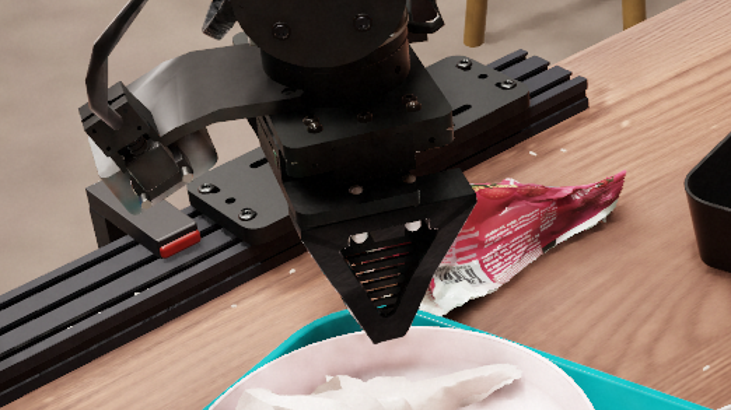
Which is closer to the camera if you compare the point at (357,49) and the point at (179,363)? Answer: point at (357,49)
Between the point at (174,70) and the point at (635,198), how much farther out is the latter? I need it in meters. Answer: 0.264
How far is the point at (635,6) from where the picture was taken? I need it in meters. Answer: 2.429
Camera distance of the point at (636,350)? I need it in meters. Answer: 0.832
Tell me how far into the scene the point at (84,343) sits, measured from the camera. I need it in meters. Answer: 0.874
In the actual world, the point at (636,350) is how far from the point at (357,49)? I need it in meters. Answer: 0.323
